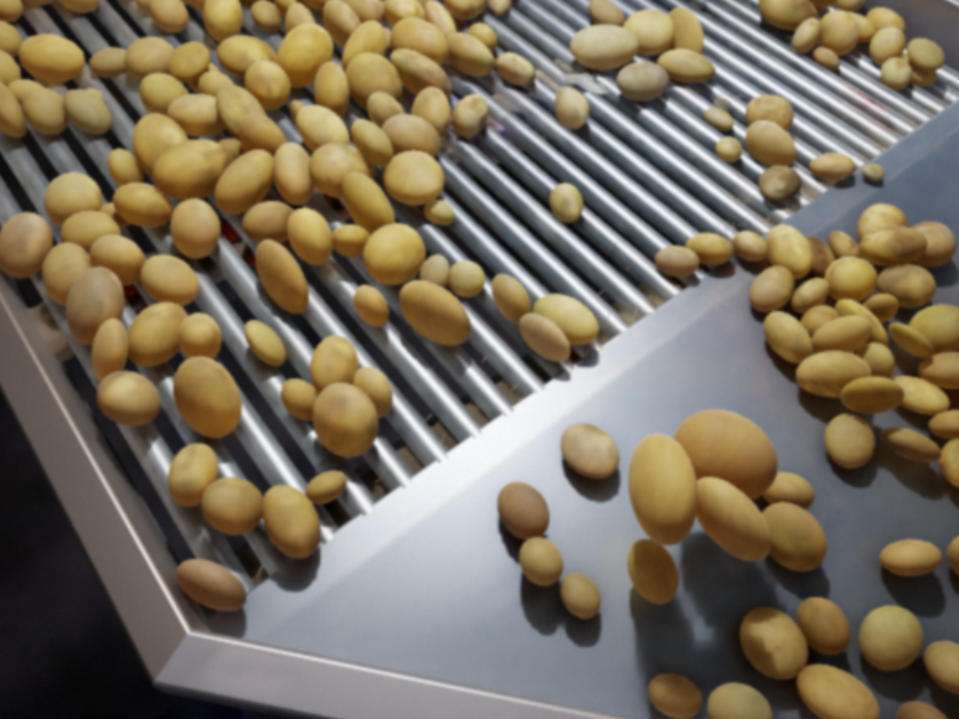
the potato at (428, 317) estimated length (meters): 0.06
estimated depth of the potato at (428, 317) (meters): 0.51
